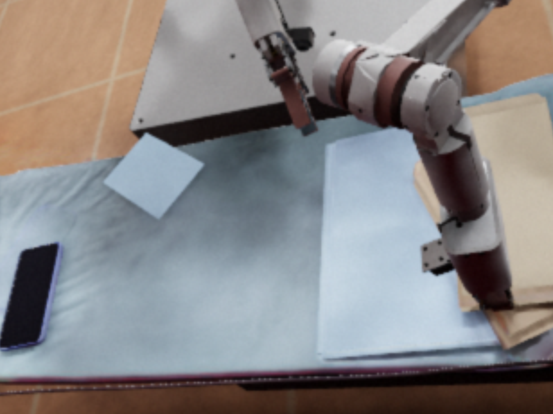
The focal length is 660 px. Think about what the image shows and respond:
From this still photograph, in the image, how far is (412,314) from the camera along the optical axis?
0.722m

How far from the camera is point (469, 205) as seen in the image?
0.477 metres

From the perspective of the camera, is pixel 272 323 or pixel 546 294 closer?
pixel 546 294

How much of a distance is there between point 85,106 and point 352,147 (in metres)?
1.296

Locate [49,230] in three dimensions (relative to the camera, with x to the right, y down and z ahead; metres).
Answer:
(-0.353, 0.036, 1.047)

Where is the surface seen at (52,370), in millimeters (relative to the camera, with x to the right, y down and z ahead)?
(-297, 217, 903)

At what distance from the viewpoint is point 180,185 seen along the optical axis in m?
0.981

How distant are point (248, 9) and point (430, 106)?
506 millimetres

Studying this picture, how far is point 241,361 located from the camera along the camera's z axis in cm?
79.1

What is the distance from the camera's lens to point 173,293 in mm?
887

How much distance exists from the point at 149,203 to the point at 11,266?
245 millimetres

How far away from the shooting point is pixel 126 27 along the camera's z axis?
6.879 feet

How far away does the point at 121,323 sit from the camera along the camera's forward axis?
0.897 m

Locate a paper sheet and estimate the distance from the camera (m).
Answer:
(158,181), 1.004 m

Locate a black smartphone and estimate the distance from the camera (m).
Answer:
[26, 287], 0.988 m

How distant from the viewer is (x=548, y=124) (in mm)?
739

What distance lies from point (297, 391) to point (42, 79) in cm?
142.6

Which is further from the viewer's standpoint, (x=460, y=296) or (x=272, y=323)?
(x=272, y=323)
